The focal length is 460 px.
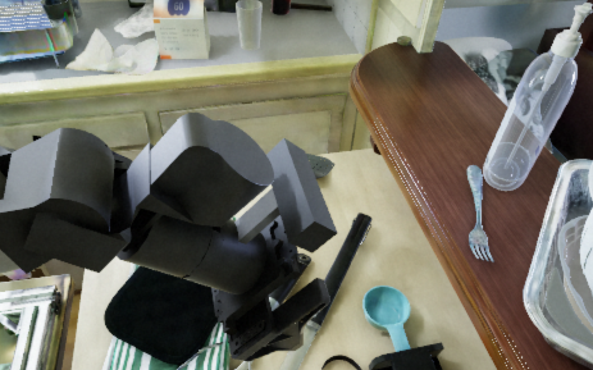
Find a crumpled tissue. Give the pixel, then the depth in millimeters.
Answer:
(90, 58), 1221 millimeters

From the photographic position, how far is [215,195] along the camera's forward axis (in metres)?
0.289

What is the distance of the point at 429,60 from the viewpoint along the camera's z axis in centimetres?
98.3

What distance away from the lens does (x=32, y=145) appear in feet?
0.957

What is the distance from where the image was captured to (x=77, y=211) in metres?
0.266

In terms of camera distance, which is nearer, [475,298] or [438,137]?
[475,298]

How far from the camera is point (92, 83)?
117.2 cm

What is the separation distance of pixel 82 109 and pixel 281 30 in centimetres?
63.7

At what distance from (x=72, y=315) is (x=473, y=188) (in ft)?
5.145

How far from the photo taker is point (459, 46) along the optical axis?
182.8 centimetres

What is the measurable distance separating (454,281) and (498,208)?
0.143 m

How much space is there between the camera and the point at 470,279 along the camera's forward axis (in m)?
0.585

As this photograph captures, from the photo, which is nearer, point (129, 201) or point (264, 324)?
point (129, 201)

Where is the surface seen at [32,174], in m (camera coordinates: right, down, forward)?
(-0.159, -0.006, 0.274)

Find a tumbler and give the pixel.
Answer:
[246,18]

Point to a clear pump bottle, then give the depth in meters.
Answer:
(546, 96), 0.578 meters

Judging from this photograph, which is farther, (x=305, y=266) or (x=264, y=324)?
(x=305, y=266)

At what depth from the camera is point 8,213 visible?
255 mm

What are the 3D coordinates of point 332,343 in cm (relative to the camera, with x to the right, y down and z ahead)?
(5.3, 23.6, 68.1)

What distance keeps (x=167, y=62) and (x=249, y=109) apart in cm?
26.4
